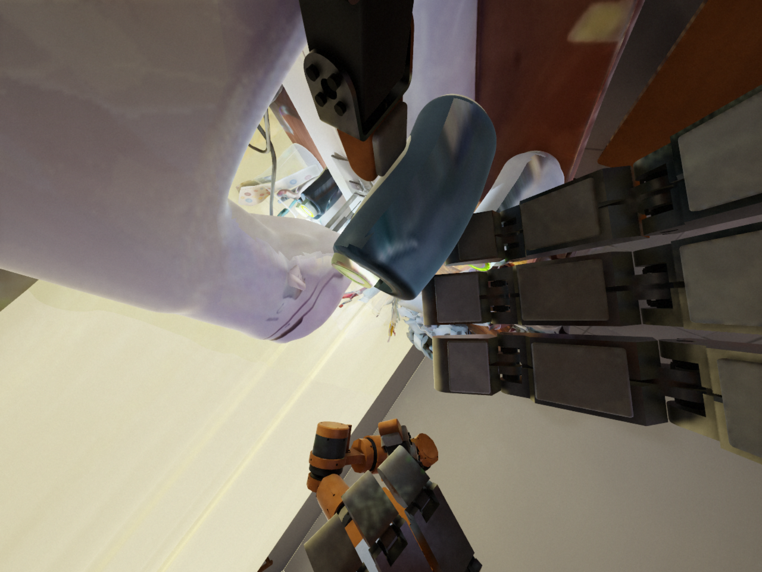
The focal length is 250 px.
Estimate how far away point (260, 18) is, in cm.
9.1
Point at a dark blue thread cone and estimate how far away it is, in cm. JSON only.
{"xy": [380, 242], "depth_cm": 10.7}
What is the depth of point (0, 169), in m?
0.06
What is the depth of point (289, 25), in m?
0.10
